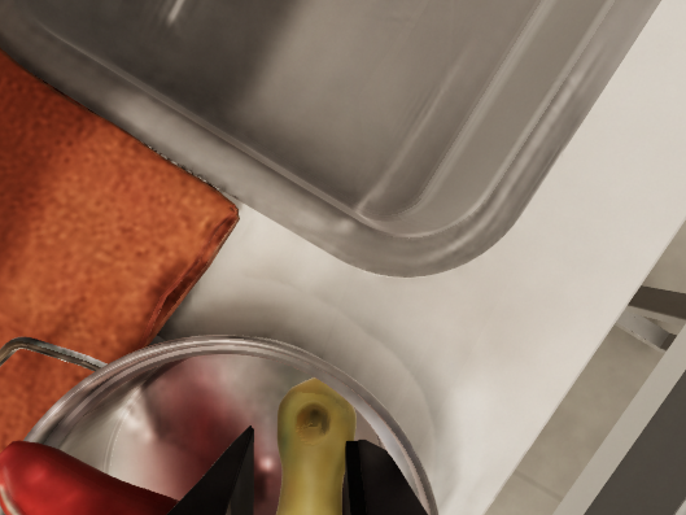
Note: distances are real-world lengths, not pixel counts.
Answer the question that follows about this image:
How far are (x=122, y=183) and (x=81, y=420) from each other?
0.062m

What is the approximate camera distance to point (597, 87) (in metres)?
0.105

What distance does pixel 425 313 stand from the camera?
0.111m

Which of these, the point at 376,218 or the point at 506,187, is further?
the point at 376,218

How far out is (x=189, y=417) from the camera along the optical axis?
100mm

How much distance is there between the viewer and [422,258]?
106 millimetres

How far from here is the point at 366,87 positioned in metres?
0.146

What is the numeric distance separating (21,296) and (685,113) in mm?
195

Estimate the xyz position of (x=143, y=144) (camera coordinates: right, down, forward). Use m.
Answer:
(-0.058, -0.033, 0.098)

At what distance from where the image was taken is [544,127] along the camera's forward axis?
10.5cm

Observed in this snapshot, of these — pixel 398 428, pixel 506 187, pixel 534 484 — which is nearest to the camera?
pixel 398 428

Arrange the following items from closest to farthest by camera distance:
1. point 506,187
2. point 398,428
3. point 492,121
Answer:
point 398,428, point 506,187, point 492,121

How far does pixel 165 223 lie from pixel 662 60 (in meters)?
0.152

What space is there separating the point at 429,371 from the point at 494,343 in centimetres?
2.2

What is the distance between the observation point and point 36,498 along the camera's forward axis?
0.209ft

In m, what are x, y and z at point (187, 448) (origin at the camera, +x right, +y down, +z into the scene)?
(-0.046, 0.056, 0.100)

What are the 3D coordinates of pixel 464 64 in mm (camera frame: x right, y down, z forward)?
(50, -80, 147)

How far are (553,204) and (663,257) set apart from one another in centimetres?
74.6

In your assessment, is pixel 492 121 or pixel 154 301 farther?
pixel 492 121

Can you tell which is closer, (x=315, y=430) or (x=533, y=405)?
(x=315, y=430)

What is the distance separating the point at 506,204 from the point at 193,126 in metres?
0.095

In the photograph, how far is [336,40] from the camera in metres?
0.144

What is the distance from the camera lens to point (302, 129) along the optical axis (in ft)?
0.479
